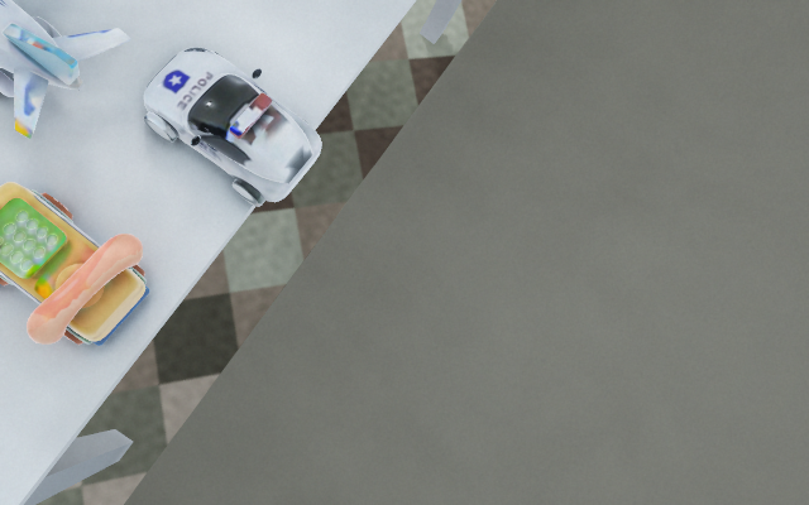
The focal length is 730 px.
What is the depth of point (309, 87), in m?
0.613
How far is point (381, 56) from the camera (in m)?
1.582
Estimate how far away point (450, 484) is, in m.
1.434
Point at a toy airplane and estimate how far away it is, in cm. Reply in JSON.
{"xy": [25, 38], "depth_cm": 49.3}
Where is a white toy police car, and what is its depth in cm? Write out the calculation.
Location: (220, 128)
Edges: (161, 67), (305, 173)
Size in the image = √((305 − 161)² + (173 − 67)²) = 179 px
Actual size ≈ 13.6 cm
Depth = focal length × actual size / size in the image = 730 × 13.6 / 179 = 55.5 cm
